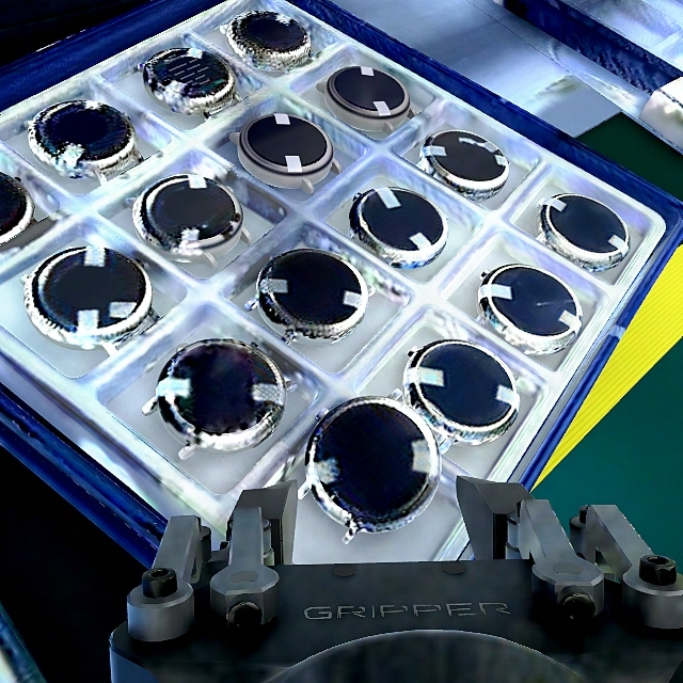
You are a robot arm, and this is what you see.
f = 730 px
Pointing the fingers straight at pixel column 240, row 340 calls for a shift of 1.9 in left and 1.6 in up.
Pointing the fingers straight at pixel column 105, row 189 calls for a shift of 4.3 in left and 3.9 in up.
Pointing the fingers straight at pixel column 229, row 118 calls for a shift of 2.5 in left and 5.4 in up.
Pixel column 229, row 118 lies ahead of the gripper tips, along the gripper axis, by 5.1 in.
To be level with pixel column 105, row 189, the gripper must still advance 3.2 in.
